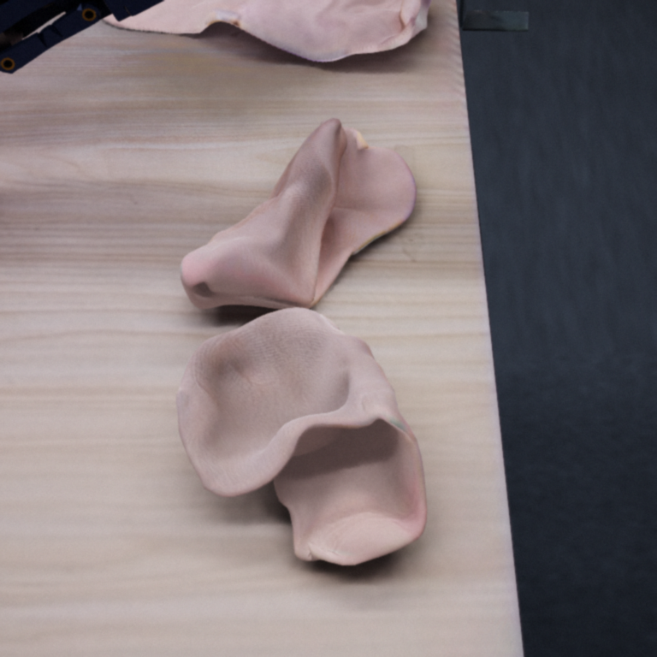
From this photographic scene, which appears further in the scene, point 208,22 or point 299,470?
point 208,22

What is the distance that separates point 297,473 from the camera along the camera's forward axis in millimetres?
659

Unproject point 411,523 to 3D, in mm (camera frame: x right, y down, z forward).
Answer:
(29, 69, 633)

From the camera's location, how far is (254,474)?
0.639m

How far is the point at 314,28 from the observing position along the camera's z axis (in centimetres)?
91.3

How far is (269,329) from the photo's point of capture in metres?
0.679

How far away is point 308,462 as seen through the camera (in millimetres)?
662

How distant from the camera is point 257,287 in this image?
0.733m

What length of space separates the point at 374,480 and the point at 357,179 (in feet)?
0.702

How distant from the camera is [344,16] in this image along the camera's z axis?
911 mm

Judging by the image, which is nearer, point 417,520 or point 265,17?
point 417,520

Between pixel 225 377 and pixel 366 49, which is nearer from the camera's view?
pixel 225 377

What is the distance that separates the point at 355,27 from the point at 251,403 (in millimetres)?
297

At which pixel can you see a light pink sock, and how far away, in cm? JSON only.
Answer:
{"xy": [369, 202], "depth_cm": 81.0}

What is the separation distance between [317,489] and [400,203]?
0.195m

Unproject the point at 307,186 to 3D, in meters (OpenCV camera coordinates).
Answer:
(-0.009, -0.060, 0.761)

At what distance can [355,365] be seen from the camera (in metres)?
0.664

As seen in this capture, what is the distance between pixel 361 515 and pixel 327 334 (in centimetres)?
8.3
